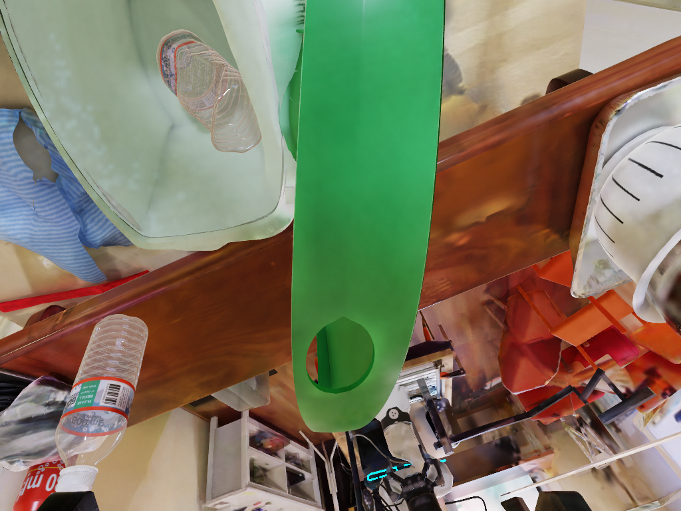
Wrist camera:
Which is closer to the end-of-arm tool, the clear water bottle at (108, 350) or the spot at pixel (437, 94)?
spot at pixel (437, 94)

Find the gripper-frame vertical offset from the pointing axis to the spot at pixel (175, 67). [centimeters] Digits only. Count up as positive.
+13.5

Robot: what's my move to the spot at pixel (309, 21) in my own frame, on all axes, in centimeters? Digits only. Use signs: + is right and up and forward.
[-0.1, +9.4, +1.3]

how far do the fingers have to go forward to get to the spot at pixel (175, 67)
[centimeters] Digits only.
31.6

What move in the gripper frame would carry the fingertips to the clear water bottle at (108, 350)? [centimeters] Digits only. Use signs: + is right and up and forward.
[-27.2, -17.0, +29.5]

